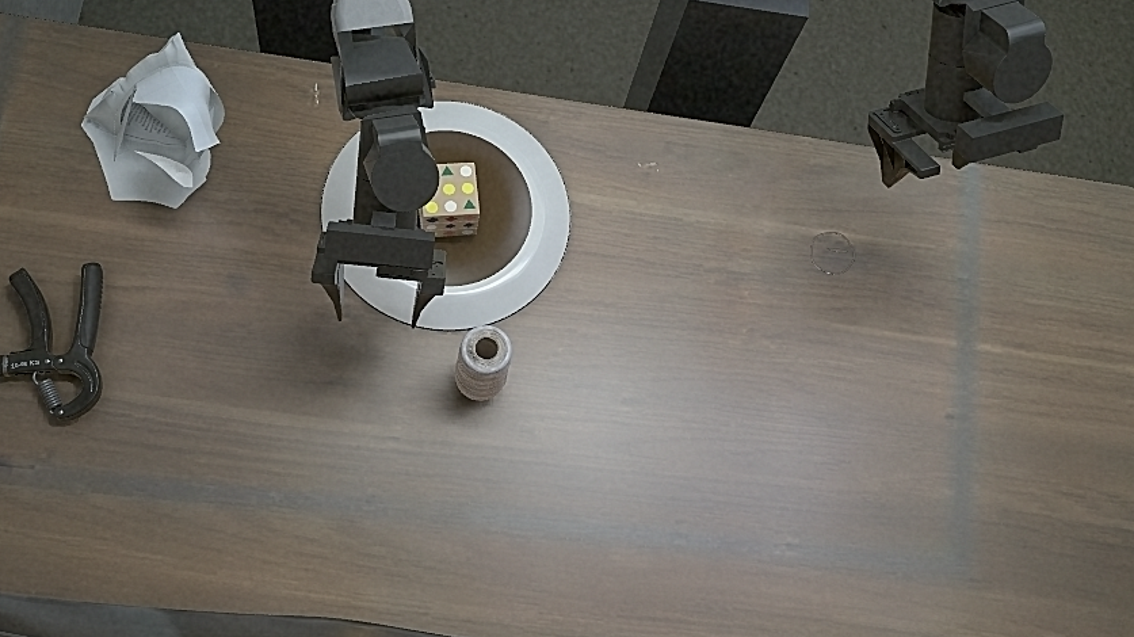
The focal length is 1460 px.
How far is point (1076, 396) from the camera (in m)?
1.568
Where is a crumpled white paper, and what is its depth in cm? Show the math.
Position in the image: (183, 111)
Endpoints: (118, 80), (199, 186)
Apparent span = sqrt((199 - 118)^2 + (186 - 80)^2) = 133 px
Real span ≈ 13.0 cm
Depth = focal length * real span / apparent span = 1460 * 13.0 / 133 = 142.7 cm
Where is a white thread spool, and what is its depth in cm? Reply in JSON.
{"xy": [480, 384], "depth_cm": 140.7}
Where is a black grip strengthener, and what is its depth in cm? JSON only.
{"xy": [75, 365], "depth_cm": 139.7}
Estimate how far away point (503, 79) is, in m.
2.553
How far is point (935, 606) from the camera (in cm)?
147.2
